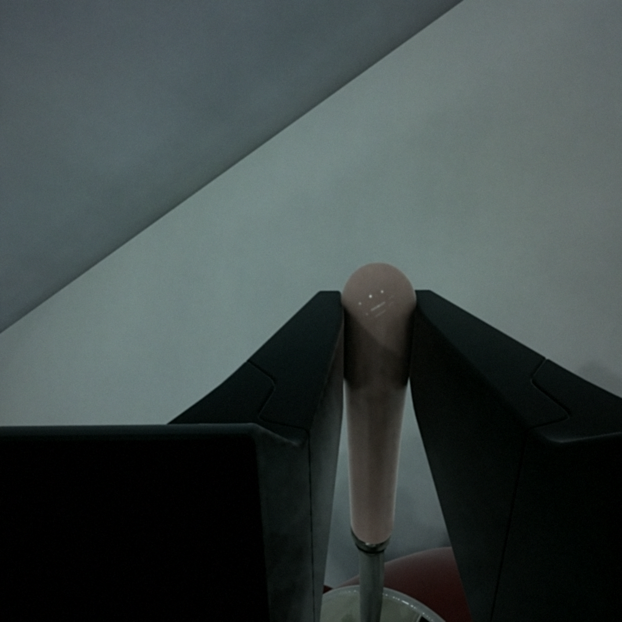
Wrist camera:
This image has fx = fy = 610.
(1) How far off is the spoon @ 384,370 from whoever took this picture?
Solution: about 3.9 inches
(2) Q: distance between the spoon @ 384,370 and the spot at pixel 55,92?
Solution: about 13.0 inches
(3) What is the depth value of the spot at pixel 415,211?
Solution: about 12.2 inches
(4) whats closer to the camera the spot at pixel 425,302 or the spot at pixel 420,182
Solution: the spot at pixel 425,302
(5) How far is the spot at pixel 446,126 from the spot at pixel 420,182?
Solution: about 1.3 inches
(6) Along the viewing direction, how far away is the spot at pixel 446,126?
Solution: about 12.2 inches
(7) depth check: the spot at pixel 69,216 vs the spot at pixel 55,92, which is farther
Solution: the spot at pixel 69,216
